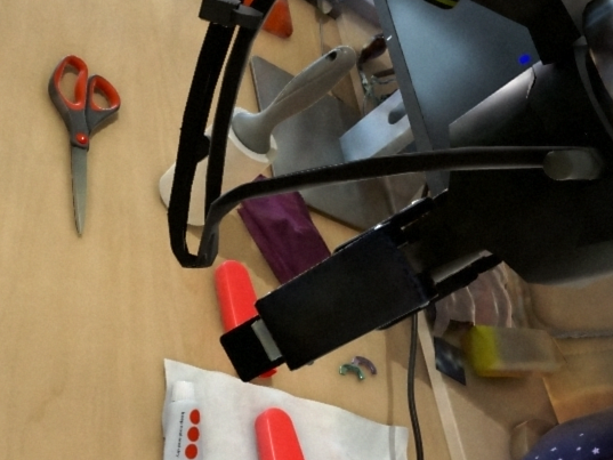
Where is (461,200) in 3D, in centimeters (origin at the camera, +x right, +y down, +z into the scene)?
(5.0, -1.0, 26.0)

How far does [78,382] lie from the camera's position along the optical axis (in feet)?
1.84

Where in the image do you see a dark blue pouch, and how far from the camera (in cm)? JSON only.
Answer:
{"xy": [594, 459], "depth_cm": 78.0}

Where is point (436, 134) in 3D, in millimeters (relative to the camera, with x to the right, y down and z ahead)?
(130, -96, 797)

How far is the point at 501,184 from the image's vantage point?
251mm

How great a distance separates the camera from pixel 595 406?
97.8 centimetres

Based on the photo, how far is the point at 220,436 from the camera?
0.63 metres

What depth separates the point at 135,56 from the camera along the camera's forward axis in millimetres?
855

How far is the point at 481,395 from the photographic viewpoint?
0.92 meters

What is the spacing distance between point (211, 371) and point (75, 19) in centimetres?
41.6

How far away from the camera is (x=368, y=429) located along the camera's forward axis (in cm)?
75.3

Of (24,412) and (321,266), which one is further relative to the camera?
(24,412)

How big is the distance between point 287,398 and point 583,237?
1.606 feet

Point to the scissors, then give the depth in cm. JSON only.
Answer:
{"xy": [82, 114], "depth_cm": 71.6}

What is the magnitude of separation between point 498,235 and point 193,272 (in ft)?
1.62

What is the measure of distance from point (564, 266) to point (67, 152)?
535 millimetres

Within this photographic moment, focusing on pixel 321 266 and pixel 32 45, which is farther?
pixel 32 45

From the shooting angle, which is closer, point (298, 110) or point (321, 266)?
point (321, 266)

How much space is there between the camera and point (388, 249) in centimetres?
23.8
